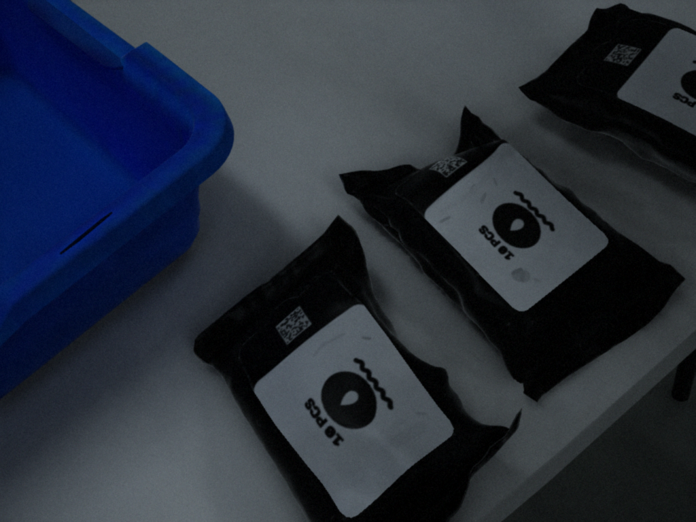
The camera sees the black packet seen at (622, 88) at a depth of fifteen inches.
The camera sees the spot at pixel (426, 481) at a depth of ten inches.
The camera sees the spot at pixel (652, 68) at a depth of fifteen inches.
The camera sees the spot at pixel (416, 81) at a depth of seventeen inches.
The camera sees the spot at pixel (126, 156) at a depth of fifteen inches.
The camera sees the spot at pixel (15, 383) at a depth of twelve inches.
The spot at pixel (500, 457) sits twelve inches from the camera.
